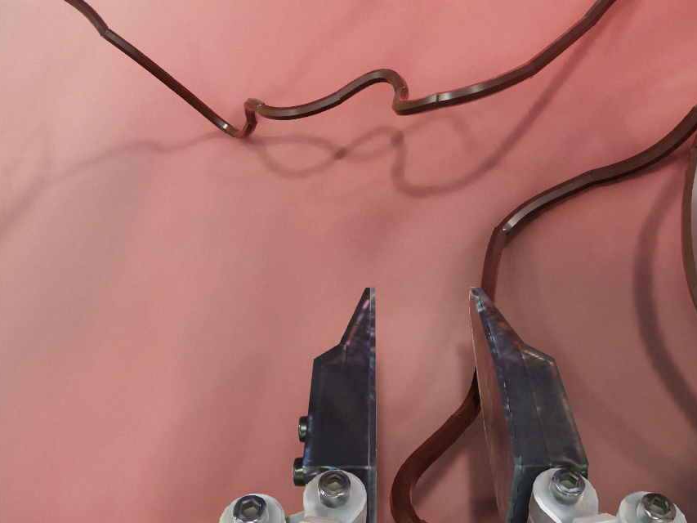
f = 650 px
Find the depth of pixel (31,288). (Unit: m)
It's roughly 0.338 m from the lens.
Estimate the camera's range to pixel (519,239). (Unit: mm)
About 197 mm from the camera.
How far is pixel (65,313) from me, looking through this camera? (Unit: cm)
Pixel (65,313) sits about 31.2 cm away.
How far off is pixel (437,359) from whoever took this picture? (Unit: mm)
I'd estimate 195 mm.
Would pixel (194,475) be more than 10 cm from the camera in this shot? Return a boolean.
true
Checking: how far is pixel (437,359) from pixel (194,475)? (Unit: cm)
Just about 9.6 cm.
